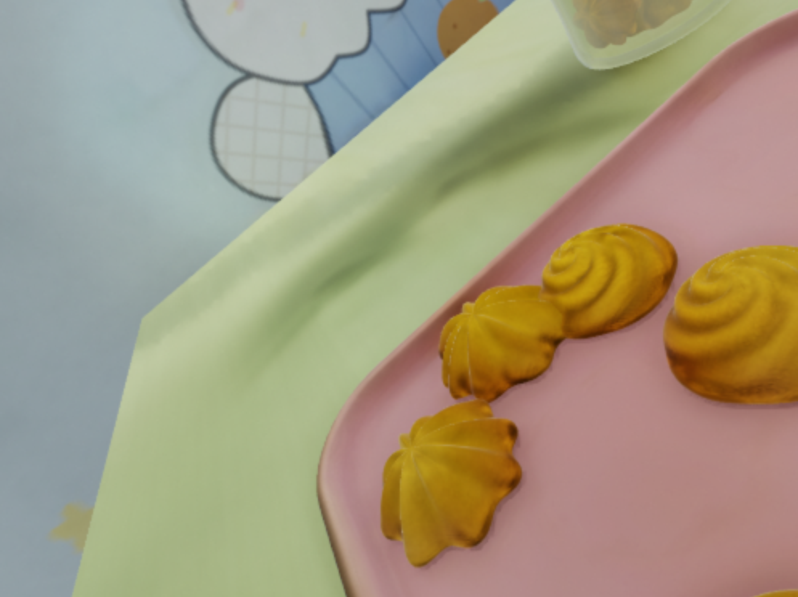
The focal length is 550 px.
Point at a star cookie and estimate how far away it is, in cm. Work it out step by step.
Pixel: (456, 474)
Edges: (404, 547), (491, 407)
Size in pixels = sqrt((491 - 404)^2 + (547 - 407)^2) = 165 px
True size ≈ 4.2 cm
Depth = focal length * true size / size in pixels = 550 * 4.2 / 165 = 14.0 cm
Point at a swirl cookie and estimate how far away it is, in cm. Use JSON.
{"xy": [793, 302], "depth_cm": 10.9}
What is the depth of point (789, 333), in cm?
10.7
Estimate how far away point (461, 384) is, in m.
0.16
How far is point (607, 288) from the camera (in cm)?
14.9
